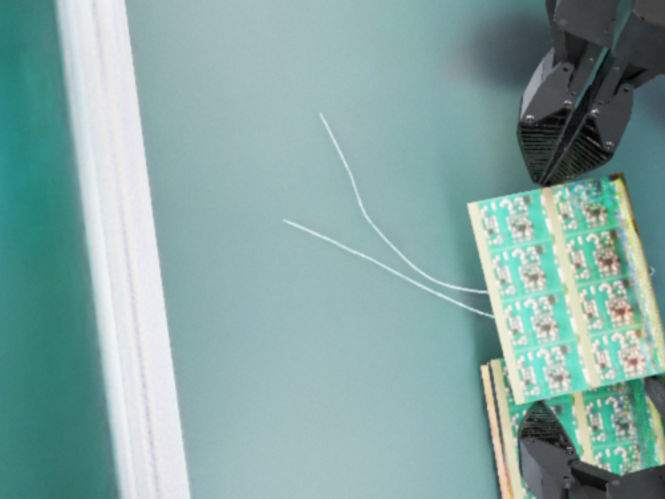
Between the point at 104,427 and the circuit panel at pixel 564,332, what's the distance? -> 28.2 centimeters
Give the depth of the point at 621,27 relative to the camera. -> 91.3 centimeters
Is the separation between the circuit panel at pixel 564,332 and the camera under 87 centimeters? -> Nope
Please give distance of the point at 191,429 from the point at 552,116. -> 28.9 centimeters
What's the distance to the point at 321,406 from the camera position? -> 117.0 centimeters
